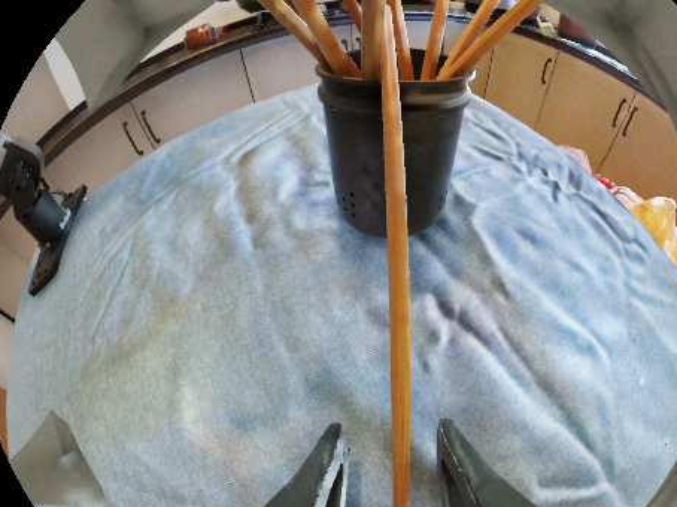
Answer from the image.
Q: In the direction the gripper is pointing, how far off is the point at (369,199), in mm? Leave out the unit.
A: 93
Q: Verify: TCP axis passes within 44 millimetres of the wooden chopstick near (400,257).
A: no
Q: The point at (366,196) is the target. How far do I shift sideways and vertically to align, in mm?
A: left by 11, then up by 71
Q: How much do the fingers need to go left or right to get in line with the point at (339,97), in mm?
A: left by 22
Q: How much do the fingers need to go left or right to get in line with the point at (369,199), in mm?
A: left by 9
